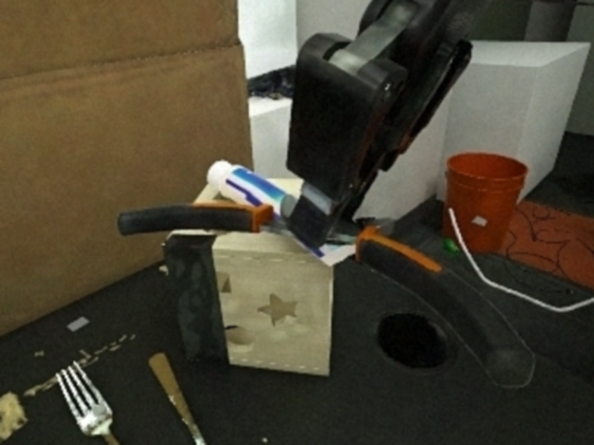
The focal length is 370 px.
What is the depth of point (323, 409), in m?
0.33
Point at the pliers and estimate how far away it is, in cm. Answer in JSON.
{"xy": [480, 326], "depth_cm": 11.6}
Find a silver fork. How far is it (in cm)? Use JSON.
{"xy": [100, 412], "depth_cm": 33.2}
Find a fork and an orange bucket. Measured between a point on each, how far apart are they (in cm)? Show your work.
Fork: at (162, 363), depth ≈ 37.5 cm
Orange bucket: at (475, 181), depth ≈ 153.6 cm
Difference across the image ≈ 99.6 cm
Depth difference = 153.6 − 37.5 = 116.1 cm
Straight-line distance = √(difference across the image² + depth difference²) = √(99.6² + 116.1²) = 153.0 cm
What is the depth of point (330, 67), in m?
0.10
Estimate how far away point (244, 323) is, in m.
0.34
